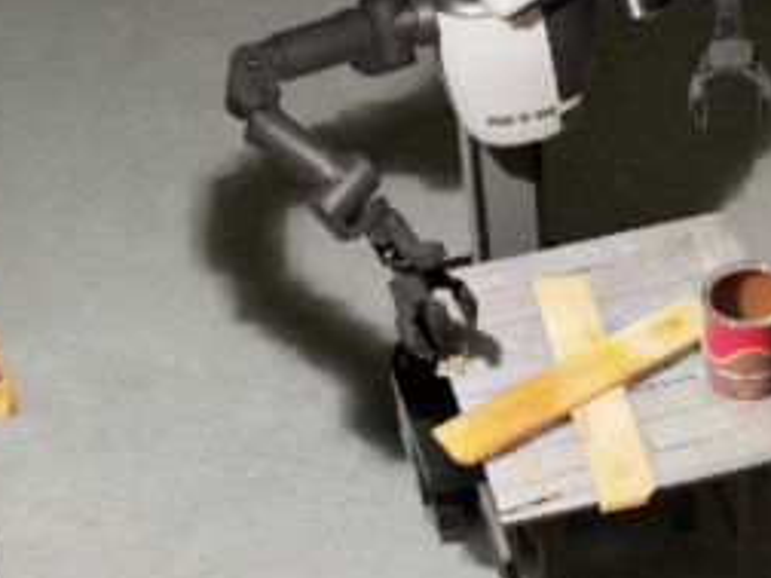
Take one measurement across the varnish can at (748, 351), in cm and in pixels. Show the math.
Physical span ≈ 25.4 cm
Edge pixels: (748, 260), (748, 402)
Span in pixels = 402 - 260 = 142 px
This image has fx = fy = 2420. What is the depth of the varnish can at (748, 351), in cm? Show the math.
Distance from the camera = focal length × physical span / span in pixels = 2420 × 25.4 / 142 = 432.9 cm
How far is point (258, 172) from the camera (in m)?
5.960
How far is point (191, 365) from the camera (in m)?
5.560
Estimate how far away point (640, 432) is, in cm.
433.5
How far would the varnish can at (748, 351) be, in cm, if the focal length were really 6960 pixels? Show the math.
Distance from the camera = focal length × physical span / span in pixels = 6960 × 25.4 / 142 = 1245.0 cm
